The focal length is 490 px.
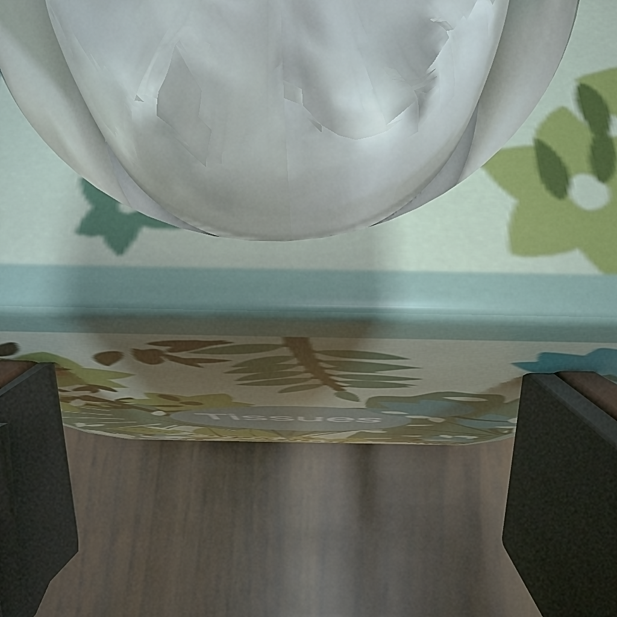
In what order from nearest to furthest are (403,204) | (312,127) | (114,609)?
1. (312,127)
2. (403,204)
3. (114,609)

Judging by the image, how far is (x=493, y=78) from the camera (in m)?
0.076

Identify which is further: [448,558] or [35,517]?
[448,558]

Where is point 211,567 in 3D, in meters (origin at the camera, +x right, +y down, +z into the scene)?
(-0.031, 0.084, 0.159)

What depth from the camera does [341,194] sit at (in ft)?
0.203

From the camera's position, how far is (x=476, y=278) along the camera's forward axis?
42 millimetres

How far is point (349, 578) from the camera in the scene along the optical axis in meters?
0.158

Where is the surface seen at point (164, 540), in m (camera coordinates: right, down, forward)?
(-0.047, 0.076, 0.162)

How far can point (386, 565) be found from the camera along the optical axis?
0.160 m

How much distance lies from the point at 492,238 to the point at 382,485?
14.2cm

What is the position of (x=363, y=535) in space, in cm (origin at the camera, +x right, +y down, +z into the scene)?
(1.8, 7.5, 16.3)

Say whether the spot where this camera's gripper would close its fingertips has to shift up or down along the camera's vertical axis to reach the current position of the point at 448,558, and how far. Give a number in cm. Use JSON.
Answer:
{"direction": "down", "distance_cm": 6.2}

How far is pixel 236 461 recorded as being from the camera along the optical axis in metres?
0.171

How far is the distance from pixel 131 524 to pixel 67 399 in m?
0.098

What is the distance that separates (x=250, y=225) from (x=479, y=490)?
14.2 cm

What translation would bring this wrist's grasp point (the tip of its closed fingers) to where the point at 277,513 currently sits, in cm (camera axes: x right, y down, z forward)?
(-0.9, 4.9, 10.1)

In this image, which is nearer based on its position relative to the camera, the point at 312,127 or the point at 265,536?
the point at 312,127

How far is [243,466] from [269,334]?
5.34 inches

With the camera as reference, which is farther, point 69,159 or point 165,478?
point 165,478

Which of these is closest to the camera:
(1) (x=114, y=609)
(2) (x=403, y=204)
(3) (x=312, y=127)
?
(3) (x=312, y=127)

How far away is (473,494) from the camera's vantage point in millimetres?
168

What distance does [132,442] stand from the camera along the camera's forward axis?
173mm

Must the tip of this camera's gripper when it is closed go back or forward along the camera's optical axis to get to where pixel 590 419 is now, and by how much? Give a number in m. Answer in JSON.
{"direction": "back", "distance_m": 0.016}

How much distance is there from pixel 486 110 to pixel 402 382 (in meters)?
0.044

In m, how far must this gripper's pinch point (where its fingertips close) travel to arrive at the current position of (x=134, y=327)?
0.029

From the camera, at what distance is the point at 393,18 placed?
5.8 cm

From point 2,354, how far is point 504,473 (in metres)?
0.162
